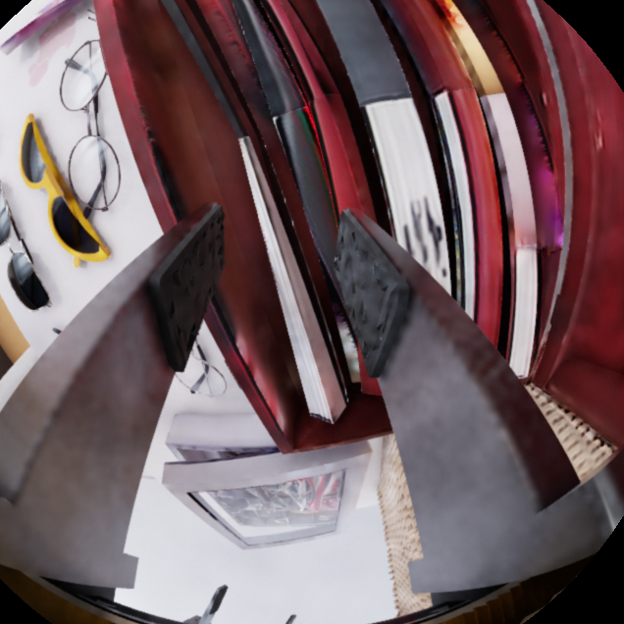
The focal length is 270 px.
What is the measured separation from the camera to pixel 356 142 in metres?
0.12

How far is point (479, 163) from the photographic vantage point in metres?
0.10

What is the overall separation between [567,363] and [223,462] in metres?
0.33

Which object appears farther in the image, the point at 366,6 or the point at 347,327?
the point at 347,327

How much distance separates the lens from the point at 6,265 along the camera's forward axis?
0.15 meters

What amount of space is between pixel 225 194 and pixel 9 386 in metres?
0.43

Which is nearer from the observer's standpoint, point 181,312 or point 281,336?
point 181,312

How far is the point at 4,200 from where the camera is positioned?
4.17 inches

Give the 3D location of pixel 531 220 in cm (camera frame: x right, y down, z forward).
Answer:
(13.8, -5.4, 12.6)

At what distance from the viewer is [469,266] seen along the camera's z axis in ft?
0.44

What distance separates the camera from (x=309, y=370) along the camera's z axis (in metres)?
0.18

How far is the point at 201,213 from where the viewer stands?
0.07 metres

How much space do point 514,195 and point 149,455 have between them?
1.625 ft

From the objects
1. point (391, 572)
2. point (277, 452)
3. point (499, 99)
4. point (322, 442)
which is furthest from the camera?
point (391, 572)

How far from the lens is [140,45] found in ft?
0.22

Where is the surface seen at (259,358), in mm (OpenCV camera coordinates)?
(-33, 30, 171)

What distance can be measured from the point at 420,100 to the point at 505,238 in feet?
0.33
